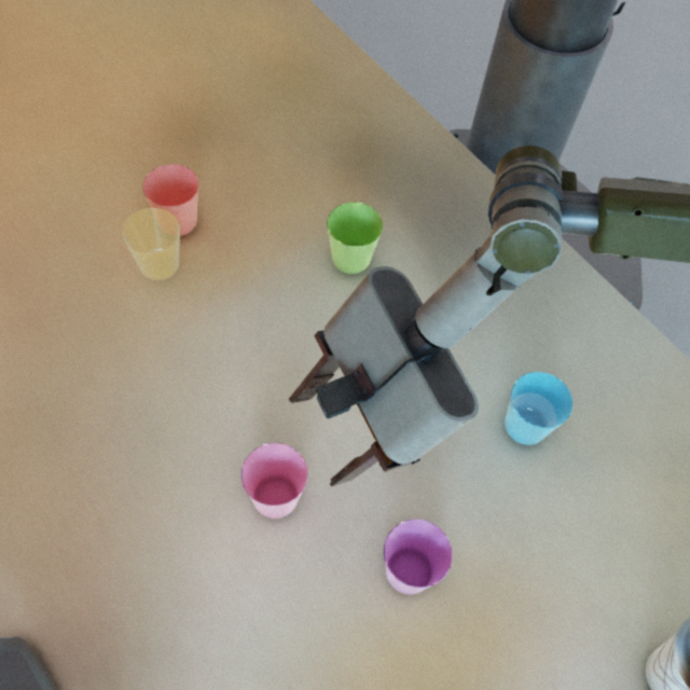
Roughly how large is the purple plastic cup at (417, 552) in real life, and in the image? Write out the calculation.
True span ≈ 7.8 cm
Endpoints: (413, 519), (423, 590)
Span in the image = √((423 − 413)² + (590 − 519)²) = 72 px
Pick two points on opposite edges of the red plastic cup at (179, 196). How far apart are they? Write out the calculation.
True span ≈ 8.4 cm
Endpoints: (152, 170), (197, 214)
Span in the image = √((197 − 152)² + (214 − 170)²) = 63 px
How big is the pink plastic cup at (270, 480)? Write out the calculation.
True span ≈ 8.6 cm
Endpoints: (256, 509), (288, 445)
Span in the image = √((288 − 256)² + (509 − 445)²) = 72 px
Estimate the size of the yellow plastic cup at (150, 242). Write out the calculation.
True span ≈ 9.6 cm
Endpoints: (150, 208), (150, 279)
Span in the image = 279 − 208 = 71 px
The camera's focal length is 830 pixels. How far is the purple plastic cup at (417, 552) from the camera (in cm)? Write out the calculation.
Distance from the camera = focal length × true span / span in the image = 830 × 7.8 / 72 = 89.9 cm
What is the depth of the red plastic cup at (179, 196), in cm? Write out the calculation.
Distance from the camera = focal length × true span / span in the image = 830 × 8.4 / 63 = 110.7 cm
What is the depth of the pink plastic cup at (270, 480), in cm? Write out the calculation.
Distance from the camera = focal length × true span / span in the image = 830 × 8.6 / 72 = 99.1 cm
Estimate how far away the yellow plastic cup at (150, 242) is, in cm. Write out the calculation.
Distance from the camera = focal length × true span / span in the image = 830 × 9.6 / 71 = 112.2 cm
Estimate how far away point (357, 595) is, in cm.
95.3
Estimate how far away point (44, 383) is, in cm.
106.0
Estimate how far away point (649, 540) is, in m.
1.00
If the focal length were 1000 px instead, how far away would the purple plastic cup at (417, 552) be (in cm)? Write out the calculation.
Distance from the camera = focal length × true span / span in the image = 1000 × 7.8 / 72 = 108.3 cm
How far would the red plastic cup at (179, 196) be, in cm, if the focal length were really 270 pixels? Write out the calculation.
Distance from the camera = focal length × true span / span in the image = 270 × 8.4 / 63 = 36.0 cm
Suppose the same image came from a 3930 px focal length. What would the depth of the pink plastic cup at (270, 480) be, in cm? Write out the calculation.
Distance from the camera = focal length × true span / span in the image = 3930 × 8.6 / 72 = 469.4 cm
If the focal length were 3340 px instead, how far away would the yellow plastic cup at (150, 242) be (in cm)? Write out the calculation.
Distance from the camera = focal length × true span / span in the image = 3340 × 9.6 / 71 = 451.6 cm
